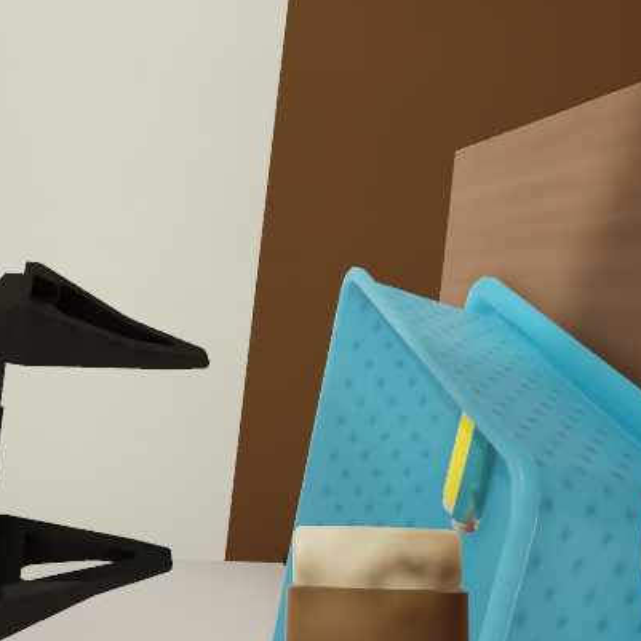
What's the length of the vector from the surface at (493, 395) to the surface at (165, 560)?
6.2 inches

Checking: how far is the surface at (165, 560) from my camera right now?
16.6 inches

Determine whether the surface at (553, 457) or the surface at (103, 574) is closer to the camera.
the surface at (553, 457)

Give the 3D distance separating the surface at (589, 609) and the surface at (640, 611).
0.8 inches

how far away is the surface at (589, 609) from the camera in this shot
12.5 inches

